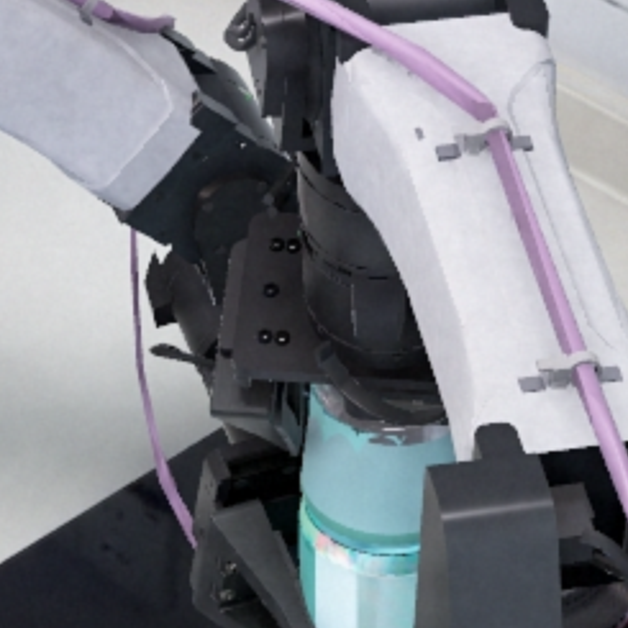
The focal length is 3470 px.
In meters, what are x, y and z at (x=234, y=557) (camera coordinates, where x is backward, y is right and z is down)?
(-1.310, -0.030, 0.092)

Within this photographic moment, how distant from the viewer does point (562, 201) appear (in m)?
0.965

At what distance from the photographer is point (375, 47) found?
1.009 metres

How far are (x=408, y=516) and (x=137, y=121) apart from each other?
18.2cm

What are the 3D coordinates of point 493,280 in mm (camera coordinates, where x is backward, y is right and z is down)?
(-940, 49, -9)

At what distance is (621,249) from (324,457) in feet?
1.852

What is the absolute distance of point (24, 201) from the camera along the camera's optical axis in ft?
5.957

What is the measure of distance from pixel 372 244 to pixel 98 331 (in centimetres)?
63.0

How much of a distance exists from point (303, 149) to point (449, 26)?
0.271ft

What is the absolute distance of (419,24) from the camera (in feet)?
3.336

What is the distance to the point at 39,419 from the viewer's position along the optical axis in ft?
5.498

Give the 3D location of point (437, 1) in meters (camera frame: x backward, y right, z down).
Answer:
(-1.035, 0.037, -0.093)

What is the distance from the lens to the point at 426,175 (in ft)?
3.191

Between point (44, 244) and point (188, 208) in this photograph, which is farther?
point (44, 244)

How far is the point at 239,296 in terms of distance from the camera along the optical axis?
119.4cm

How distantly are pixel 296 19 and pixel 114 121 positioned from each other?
0.265 meters

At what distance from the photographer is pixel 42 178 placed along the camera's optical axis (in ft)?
6.011

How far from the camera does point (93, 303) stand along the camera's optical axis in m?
1.748

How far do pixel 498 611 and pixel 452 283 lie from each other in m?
0.107
